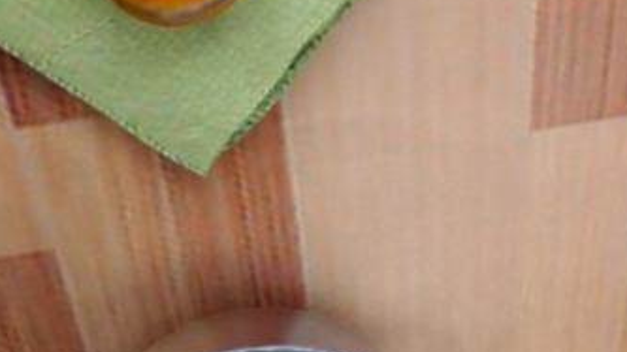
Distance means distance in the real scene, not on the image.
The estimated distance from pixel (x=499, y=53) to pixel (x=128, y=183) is 3.6 inches.
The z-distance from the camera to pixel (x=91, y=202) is 6.3 inches.
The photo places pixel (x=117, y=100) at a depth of 5.7 inches.
